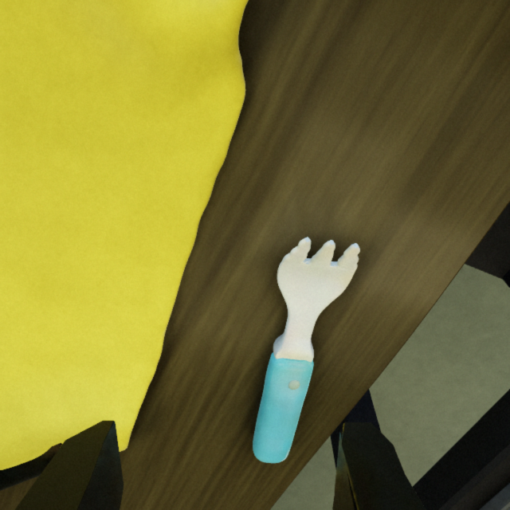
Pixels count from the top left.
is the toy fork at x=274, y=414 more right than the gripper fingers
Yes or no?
Yes.

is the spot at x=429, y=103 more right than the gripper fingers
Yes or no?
Yes.

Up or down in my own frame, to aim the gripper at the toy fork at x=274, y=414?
Down.

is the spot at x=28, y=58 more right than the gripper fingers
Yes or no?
No.

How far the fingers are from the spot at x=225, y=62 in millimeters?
~92 millimeters.

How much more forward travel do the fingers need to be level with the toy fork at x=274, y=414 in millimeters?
~37 millimeters.

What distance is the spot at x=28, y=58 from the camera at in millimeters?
~114 millimeters.

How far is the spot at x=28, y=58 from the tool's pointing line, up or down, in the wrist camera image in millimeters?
Up 84 millimeters.

